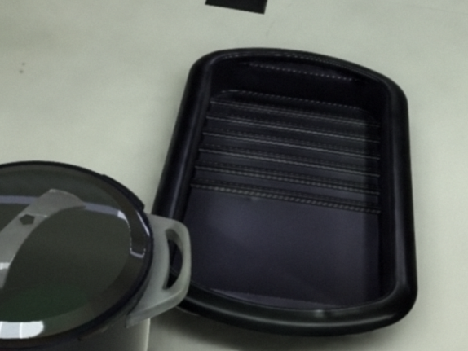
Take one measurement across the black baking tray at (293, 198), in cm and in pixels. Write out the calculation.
Physical span ≈ 15.8 cm
Opposite edges: (154, 198), (412, 185)
Span in the image = sqrt((412 - 154)^2 + (198 - 185)^2) = 258 px
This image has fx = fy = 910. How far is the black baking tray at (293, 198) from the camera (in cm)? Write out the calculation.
Distance from the camera = focal length * physical span / span in the image = 910 * 15.8 / 258 = 55.7 cm
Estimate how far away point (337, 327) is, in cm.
47.5
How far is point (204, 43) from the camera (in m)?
0.710
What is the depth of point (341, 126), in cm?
65.0
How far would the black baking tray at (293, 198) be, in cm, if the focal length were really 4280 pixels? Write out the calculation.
Distance from the camera = focal length * physical span / span in the image = 4280 * 15.8 / 258 = 262.1 cm
